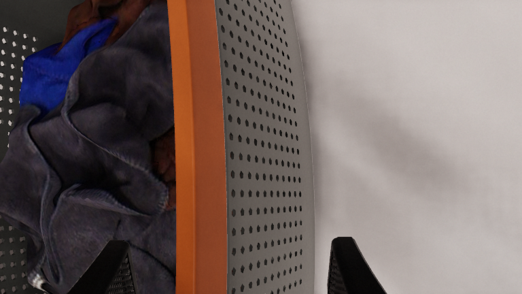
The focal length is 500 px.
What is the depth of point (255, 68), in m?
0.31
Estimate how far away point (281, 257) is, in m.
0.32
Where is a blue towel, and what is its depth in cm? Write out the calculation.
Location: (45, 72)
Edge pixels: (19, 95), (116, 20)
Size in the image = sqrt((116 - 19)**2 + (95 - 20)**2) = 123 px
Actual size ~ 10.1 cm
Depth = focal length * actual size / size in the image = 500 * 10.1 / 123 = 41.1 cm
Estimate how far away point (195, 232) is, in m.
0.21
